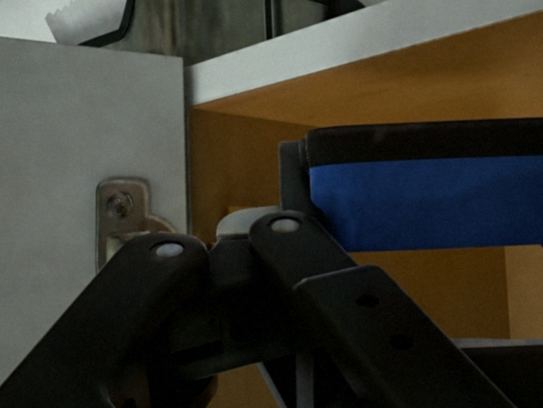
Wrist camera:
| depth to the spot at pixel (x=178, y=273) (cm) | 11.3 |
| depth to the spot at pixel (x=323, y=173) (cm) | 13.6 |
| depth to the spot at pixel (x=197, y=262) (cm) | 11.7 |
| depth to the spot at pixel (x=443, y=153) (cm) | 13.3 |
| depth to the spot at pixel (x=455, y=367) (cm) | 8.5 |
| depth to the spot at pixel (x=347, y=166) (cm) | 13.4 |
